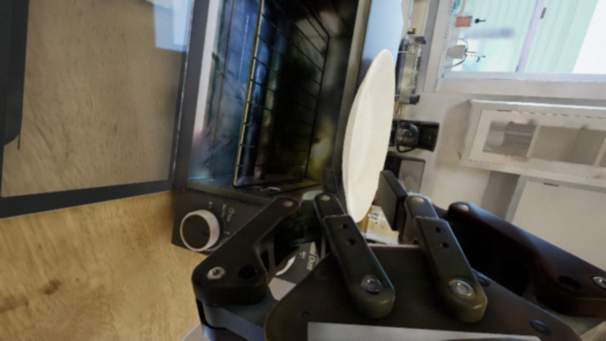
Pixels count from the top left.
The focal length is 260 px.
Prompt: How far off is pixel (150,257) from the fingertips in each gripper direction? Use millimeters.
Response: left: 222, down: 143, forward: 81

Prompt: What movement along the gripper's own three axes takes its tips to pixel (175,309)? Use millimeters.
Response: left: 218, down: 247, forward: 93

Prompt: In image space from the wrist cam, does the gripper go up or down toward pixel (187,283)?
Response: down

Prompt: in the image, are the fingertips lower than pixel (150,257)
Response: no

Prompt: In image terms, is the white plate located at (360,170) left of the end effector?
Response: no

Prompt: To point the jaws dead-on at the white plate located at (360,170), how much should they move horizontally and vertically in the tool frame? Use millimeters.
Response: right: 30, down: 44

